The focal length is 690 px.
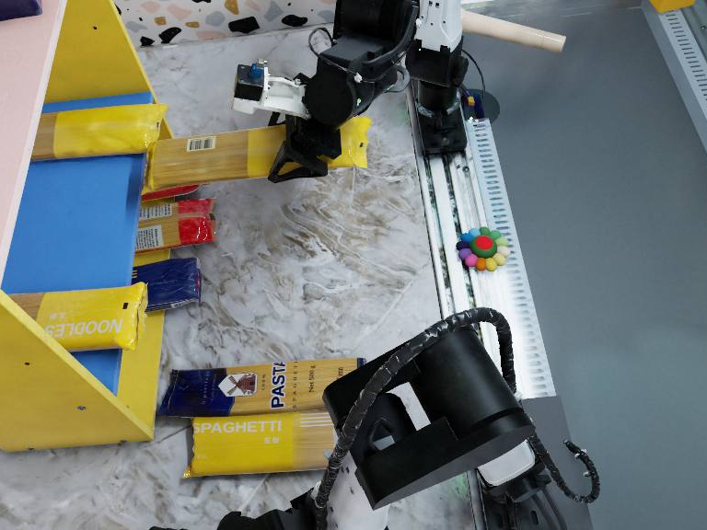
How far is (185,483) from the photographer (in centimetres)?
87.0

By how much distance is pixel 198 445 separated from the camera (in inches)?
34.27

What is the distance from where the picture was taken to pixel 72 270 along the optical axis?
88.0 centimetres

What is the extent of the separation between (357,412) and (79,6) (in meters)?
0.73

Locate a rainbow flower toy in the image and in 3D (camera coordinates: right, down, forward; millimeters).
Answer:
[493,254], at (201, -15, 991)

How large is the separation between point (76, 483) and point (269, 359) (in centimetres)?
29.4

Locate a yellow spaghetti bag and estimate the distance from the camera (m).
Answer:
(240,451), 0.862 m

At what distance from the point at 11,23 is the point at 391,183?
576mm

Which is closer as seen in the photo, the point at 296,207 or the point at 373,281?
the point at 373,281

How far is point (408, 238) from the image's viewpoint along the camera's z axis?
103.7 centimetres

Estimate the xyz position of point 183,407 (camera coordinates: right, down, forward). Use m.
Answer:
(-0.221, 0.185, 0.890)

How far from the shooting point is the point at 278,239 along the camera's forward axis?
3.459ft

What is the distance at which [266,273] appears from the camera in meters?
1.02

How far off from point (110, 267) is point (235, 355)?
0.21 m

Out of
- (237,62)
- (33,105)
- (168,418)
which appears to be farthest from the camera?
(237,62)

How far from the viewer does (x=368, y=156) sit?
1.13 metres

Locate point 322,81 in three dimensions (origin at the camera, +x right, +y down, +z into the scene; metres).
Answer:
(-0.032, -0.189, 0.706)

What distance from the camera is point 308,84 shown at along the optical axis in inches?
28.13

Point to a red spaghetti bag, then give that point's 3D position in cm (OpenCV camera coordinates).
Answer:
[178,229], at (-26.7, -5.4, 104.0)

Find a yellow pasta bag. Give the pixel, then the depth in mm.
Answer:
[221, 155], 882 mm

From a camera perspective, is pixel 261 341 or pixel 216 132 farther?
pixel 216 132
